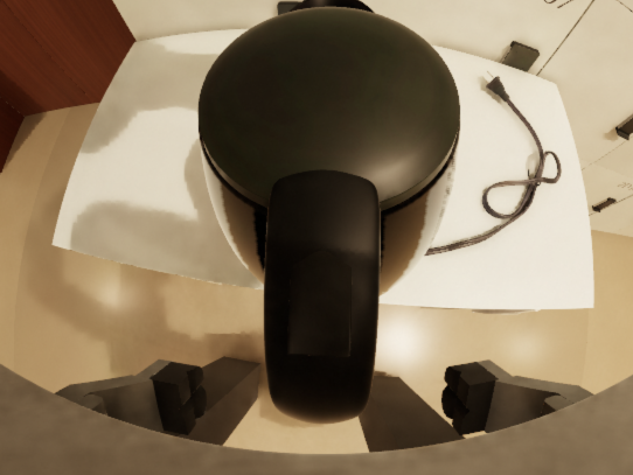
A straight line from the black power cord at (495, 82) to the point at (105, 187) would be 58.0 cm long.
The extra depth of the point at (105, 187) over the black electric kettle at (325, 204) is 25.2 cm.
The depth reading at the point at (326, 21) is 10.4 cm.
